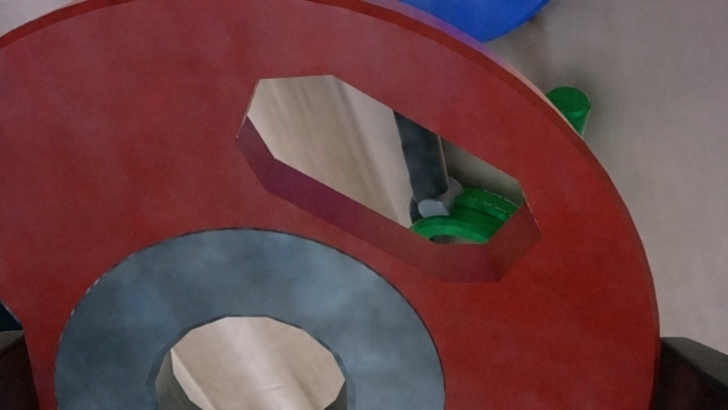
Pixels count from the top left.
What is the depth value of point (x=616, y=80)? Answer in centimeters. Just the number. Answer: 13.3
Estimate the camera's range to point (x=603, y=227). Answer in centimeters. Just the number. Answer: 8.2
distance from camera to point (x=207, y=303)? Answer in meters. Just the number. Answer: 0.085
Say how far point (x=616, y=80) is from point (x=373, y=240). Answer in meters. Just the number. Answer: 0.070
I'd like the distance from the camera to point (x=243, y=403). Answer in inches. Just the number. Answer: 12.7
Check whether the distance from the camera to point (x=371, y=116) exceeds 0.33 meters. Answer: No
